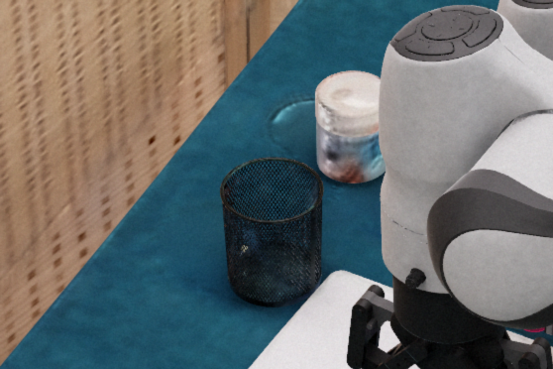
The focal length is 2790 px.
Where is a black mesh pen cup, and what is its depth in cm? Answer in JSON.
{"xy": [258, 270], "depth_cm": 249.1}
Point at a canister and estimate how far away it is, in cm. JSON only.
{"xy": [351, 169], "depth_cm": 257.4}
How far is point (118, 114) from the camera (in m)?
3.186
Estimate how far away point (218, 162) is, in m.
2.612
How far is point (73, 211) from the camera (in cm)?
319.6
